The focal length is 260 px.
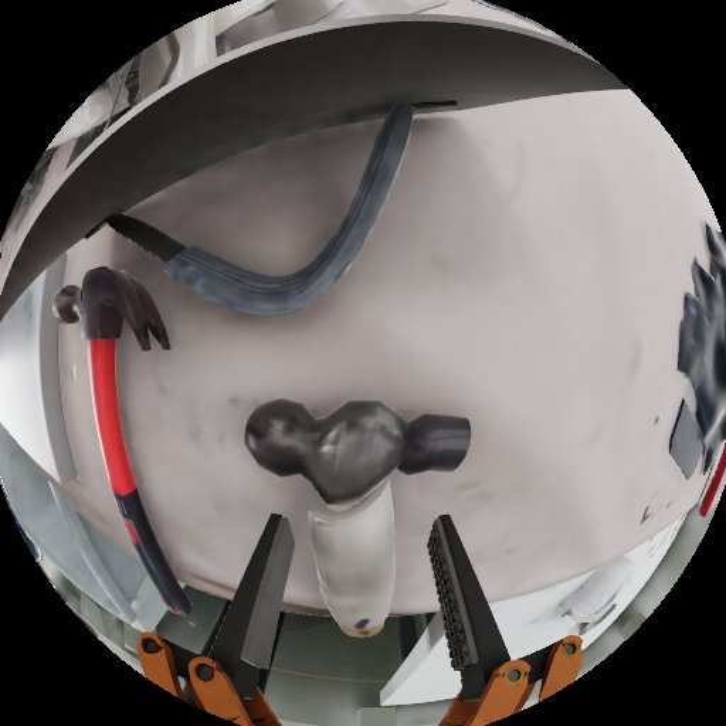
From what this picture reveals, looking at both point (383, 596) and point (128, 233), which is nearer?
point (128, 233)

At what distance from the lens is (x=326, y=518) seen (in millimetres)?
86

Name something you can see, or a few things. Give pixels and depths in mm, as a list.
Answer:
- curved panel [353, 68]: 29 mm
- ball peen hammer [345, 479]: 84 mm

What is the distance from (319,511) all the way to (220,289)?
9.0 cm

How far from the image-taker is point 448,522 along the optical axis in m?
0.088

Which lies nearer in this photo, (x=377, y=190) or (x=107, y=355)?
(x=377, y=190)

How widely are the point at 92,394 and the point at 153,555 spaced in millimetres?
119

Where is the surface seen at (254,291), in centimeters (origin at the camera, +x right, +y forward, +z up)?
(-4.0, 8.9, 2.6)

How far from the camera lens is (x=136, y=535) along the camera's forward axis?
103 mm

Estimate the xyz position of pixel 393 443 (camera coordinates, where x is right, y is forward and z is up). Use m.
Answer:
(0.011, 0.090, -0.028)

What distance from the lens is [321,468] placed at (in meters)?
0.085

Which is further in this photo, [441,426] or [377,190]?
[441,426]

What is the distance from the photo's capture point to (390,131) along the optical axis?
0.063 m

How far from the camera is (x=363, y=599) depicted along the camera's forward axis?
0.090 metres

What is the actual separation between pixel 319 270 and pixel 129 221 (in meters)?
0.093

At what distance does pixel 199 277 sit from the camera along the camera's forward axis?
0.256 ft

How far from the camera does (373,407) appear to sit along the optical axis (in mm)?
93

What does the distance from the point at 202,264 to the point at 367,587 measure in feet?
0.501
